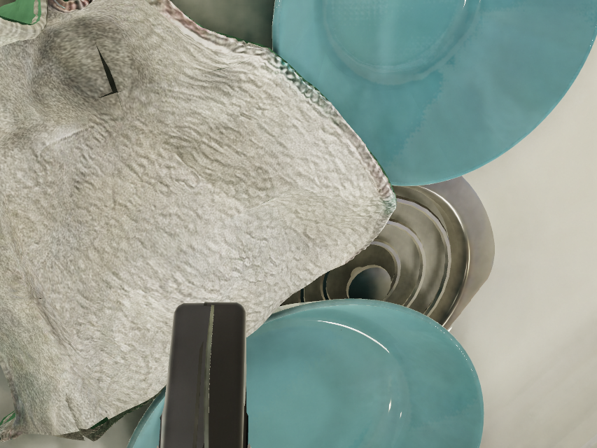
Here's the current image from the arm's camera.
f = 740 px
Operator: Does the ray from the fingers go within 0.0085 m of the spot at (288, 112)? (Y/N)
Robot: N.
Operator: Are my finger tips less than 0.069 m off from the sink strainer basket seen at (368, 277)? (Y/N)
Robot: N.
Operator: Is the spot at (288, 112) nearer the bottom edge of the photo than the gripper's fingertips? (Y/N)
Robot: N.
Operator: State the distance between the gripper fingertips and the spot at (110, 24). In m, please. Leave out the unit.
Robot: 0.100
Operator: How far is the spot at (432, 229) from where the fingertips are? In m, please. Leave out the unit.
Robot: 0.184
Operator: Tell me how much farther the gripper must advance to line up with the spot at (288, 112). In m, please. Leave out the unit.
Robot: 0.080
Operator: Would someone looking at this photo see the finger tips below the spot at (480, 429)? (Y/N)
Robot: N.
